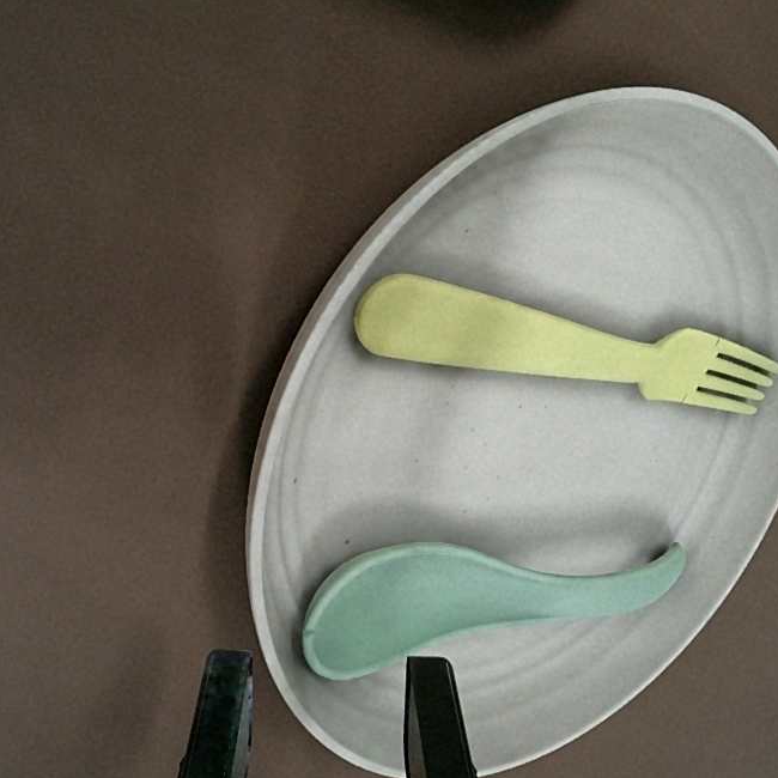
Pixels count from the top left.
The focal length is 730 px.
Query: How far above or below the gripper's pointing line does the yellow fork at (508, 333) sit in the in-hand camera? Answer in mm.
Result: Up: 47 mm.
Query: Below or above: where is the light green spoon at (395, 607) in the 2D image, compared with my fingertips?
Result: Above.
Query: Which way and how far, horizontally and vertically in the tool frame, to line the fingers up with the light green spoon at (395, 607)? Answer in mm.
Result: Right: 18 mm and down: 34 mm.
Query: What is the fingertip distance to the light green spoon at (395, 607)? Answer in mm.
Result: Approximately 82 mm.
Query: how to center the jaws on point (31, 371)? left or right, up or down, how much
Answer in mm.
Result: Left: 63 mm and up: 48 mm.
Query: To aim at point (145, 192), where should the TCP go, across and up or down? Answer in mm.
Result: Left: 39 mm and up: 84 mm.
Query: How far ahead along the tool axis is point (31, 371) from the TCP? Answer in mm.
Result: Approximately 38 mm.
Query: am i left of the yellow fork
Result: Yep.
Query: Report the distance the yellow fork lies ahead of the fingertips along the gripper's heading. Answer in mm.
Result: Approximately 72 mm.
